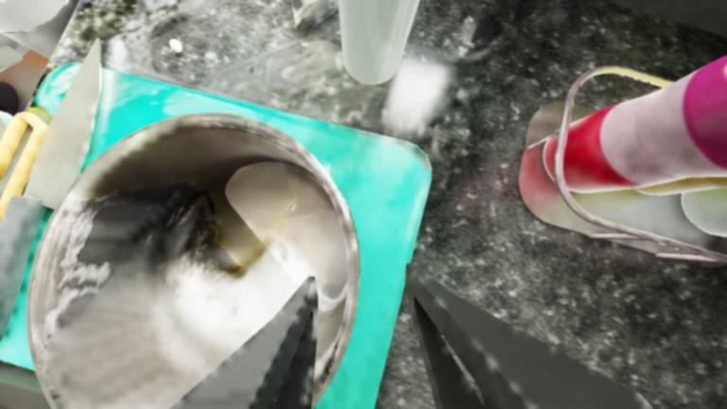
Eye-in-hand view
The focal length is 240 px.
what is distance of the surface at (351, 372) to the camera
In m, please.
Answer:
0.214 m
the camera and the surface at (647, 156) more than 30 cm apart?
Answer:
no
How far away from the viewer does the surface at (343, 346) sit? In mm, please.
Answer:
119 mm
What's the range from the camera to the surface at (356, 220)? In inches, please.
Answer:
9.0 in
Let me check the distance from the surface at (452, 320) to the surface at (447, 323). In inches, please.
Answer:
0.2 in
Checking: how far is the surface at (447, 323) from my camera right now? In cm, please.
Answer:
6.7 cm
